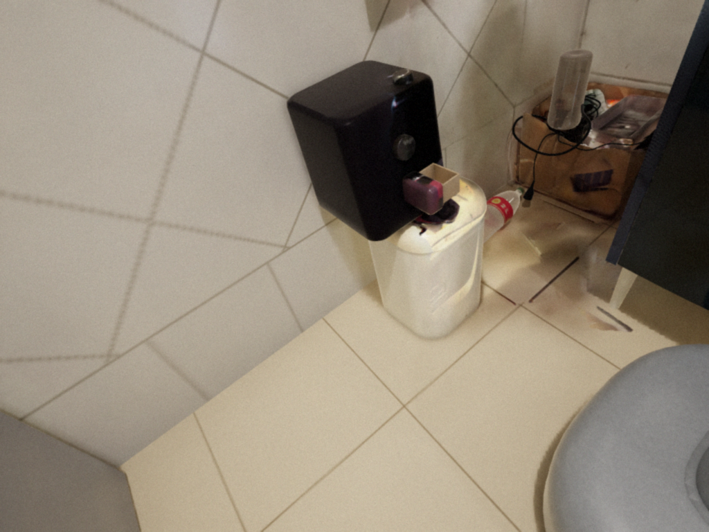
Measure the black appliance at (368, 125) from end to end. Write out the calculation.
True span ≈ 36.9 cm
Edge pixels: (351, 65), (398, 230)
Span in pixels = √((398 - 351)² + (230 - 65)²) = 172 px
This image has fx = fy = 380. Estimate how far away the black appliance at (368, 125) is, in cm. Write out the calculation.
Depth = focal length × true span / span in pixels = 380 × 36.9 / 172 = 81.5 cm
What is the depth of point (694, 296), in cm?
80.3
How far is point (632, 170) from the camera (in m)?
1.201
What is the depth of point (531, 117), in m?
1.292
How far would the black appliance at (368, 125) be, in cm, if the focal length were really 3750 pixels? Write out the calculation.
Depth = focal length × true span / span in pixels = 3750 × 36.9 / 172 = 804.5 cm
